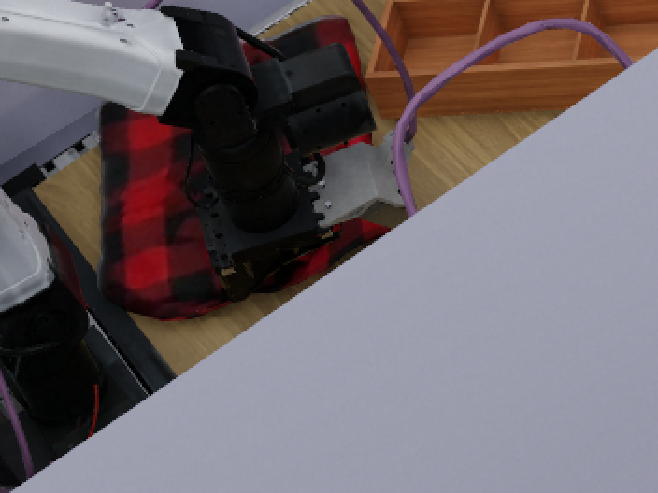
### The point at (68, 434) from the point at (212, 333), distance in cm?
14

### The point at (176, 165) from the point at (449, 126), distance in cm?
23

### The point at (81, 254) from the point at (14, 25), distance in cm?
43

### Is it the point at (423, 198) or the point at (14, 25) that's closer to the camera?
point at (14, 25)

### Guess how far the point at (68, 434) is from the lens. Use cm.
224

